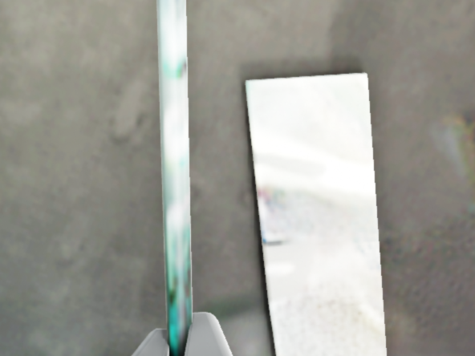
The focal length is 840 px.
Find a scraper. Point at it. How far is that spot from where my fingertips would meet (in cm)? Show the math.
Where the fingertips would meet: pixel (184, 351), depth ≈ 12.7 cm
Scraper: pixel (339, 288), depth ≈ 16.3 cm
Forward = object depth − fingertip depth = 16.3 − 12.7 = 3.6 cm
Right of the fingertips ≈ 2.8 cm
Down from the fingertips ≈ -1.0 cm
Distance = √(forward² + right² + down²) = √(3.6² + 2.8² + (-1.0)²) = 4.7 cm
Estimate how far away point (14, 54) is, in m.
0.150
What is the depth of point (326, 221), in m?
0.159
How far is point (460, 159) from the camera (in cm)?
15.8
